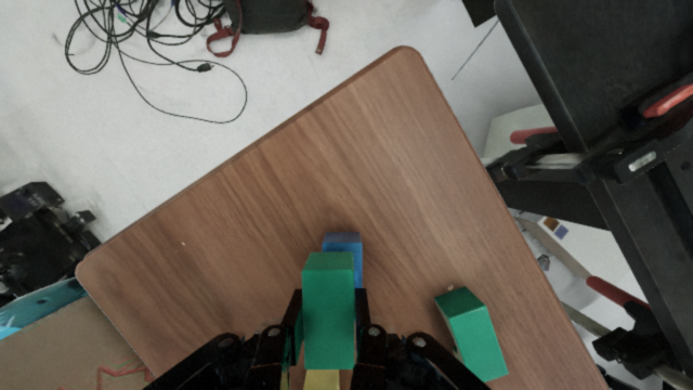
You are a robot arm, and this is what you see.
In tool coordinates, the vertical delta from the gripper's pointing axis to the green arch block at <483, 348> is 4.7 cm down.
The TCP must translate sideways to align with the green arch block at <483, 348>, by 11.1 cm right.
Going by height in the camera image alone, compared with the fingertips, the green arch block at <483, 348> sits lower.
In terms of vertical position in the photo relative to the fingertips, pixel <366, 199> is further up.
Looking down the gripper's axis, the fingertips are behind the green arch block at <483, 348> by 1.7 cm.
